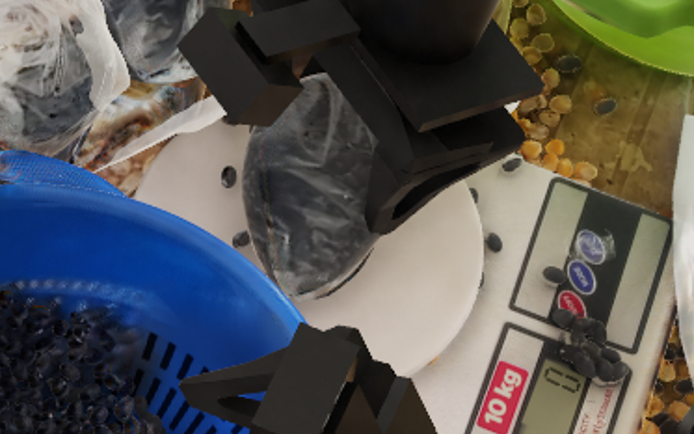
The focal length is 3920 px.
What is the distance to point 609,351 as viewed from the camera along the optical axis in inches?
65.31

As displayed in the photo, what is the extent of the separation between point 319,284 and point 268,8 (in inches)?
4.63

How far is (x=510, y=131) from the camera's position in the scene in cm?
159.5

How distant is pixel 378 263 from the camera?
1658 millimetres

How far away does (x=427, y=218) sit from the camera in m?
1.671

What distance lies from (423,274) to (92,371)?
0.147m

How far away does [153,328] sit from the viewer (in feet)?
5.291

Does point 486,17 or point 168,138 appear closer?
point 486,17

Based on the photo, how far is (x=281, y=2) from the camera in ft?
5.239

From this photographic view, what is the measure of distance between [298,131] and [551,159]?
0.158 metres

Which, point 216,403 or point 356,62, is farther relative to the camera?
point 356,62

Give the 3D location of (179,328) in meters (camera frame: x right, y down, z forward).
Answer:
(-0.069, 0.046, 1.607)

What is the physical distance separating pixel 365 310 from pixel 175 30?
14.6cm

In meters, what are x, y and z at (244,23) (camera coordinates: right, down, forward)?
(-0.040, -0.075, 1.517)

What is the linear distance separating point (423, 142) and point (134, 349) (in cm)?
15.8

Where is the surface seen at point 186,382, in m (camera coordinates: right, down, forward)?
(-0.059, 0.061, 1.438)

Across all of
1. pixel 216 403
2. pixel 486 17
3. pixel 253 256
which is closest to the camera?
pixel 216 403

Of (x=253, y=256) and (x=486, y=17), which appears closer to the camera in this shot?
(x=486, y=17)

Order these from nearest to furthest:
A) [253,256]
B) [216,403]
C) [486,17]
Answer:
[216,403] < [486,17] < [253,256]

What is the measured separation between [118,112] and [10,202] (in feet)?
0.363

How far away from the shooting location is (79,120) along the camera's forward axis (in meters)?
1.611

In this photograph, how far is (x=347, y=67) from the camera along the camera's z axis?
156.9cm

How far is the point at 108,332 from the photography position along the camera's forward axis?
1.619 metres
